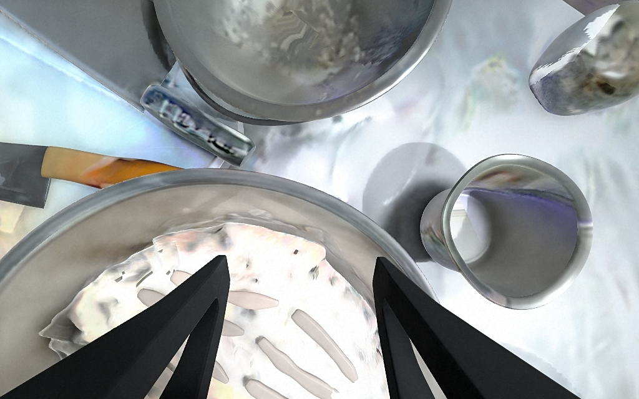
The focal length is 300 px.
What lateral offset separates the long wavy pale strip at (279, 362) from the gripper's fingertips in cm? Count right as positive. -2.6
How much distance separates the camera from the long wavy pale strip at (279, 362) in cm? 25.5
Report the horizontal and vertical correction that brings the gripper in line with point (91, 55). Report lengths in cm. Positive means right and down. (-20.5, -4.8)
From the wrist camera, does the small steel cup at (487, 229) show up left or right of the gripper? right
